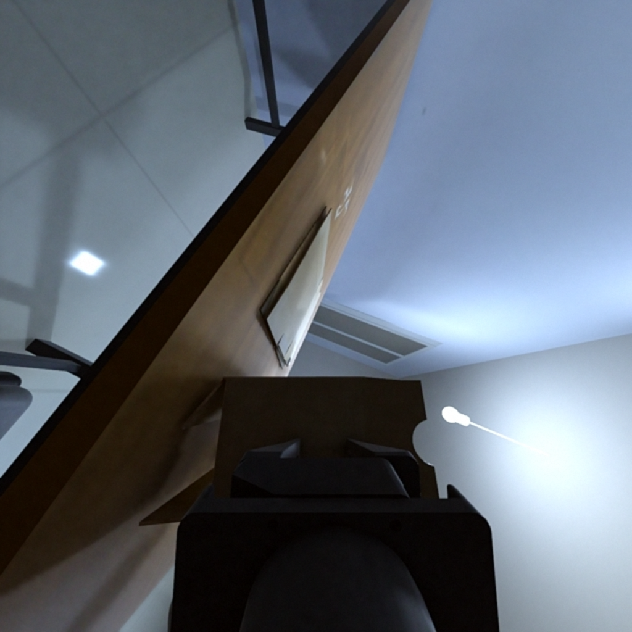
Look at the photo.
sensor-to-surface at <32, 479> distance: 0.10 m
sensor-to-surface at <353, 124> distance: 0.33 m
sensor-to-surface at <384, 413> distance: 0.17 m
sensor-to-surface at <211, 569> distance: 0.06 m
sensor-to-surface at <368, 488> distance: 0.08 m
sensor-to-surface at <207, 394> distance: 0.20 m
